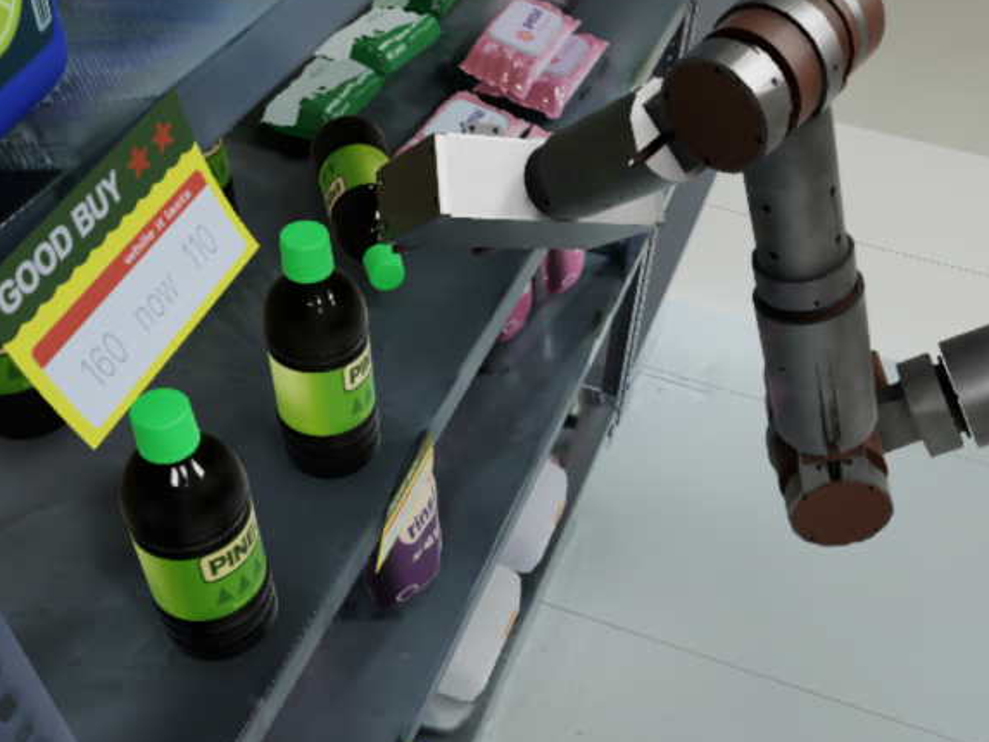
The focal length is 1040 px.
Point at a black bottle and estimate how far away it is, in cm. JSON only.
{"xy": [318, 399], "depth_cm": 66.8}
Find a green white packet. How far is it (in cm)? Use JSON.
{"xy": [347, 76], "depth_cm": 105.1}
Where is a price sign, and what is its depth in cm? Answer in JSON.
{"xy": [151, 266], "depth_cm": 35.1}
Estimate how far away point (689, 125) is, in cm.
45.9
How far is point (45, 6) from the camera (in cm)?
33.1
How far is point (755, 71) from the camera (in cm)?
42.5
